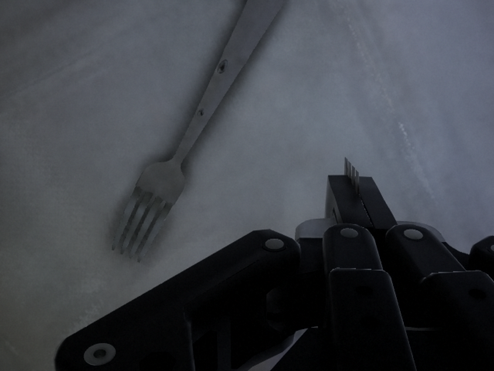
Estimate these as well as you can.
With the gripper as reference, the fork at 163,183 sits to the left.
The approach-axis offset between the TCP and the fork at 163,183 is 15.4 cm.
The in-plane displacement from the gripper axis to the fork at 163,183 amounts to 8.7 cm left and 5.9 cm down.
